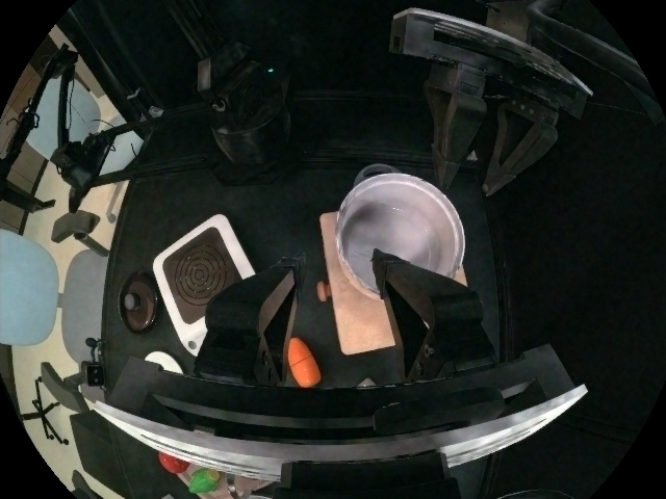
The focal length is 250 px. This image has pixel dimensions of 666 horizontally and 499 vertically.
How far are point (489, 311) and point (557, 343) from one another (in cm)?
13.3

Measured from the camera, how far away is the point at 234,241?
33.3 cm

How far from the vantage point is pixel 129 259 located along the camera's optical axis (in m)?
0.357

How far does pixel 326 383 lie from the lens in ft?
1.025

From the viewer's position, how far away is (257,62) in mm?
277

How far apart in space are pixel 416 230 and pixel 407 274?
169mm

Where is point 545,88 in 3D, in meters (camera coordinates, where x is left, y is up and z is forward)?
(-0.136, 0.103, 0.091)

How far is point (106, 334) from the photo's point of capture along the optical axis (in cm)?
31.5

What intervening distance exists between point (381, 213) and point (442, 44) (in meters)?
0.186

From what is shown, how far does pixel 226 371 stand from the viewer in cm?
6.1

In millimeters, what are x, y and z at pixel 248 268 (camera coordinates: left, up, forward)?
(116, -26, 323)

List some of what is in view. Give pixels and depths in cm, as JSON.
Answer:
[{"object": "dark pot lid", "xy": [139, 318], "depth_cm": 31.5}]

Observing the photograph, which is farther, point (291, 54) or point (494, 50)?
point (291, 54)

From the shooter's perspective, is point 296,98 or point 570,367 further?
point 296,98

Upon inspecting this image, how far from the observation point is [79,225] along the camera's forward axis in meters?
0.459

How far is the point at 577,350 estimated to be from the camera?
0.179 metres

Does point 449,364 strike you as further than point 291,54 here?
No

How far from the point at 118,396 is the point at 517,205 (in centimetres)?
47.8
